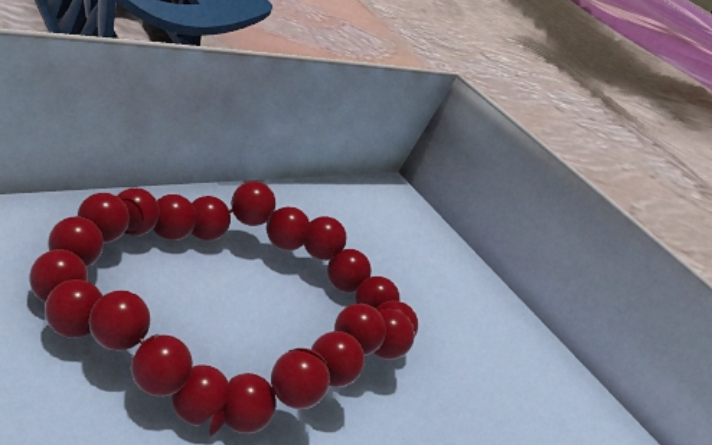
camera depth of the red bead bracelet near (309, 369) (millimetres)	115
point (313, 75) z distance from camera (millimetres)	174
depth at point (608, 150) (millimetres)	300
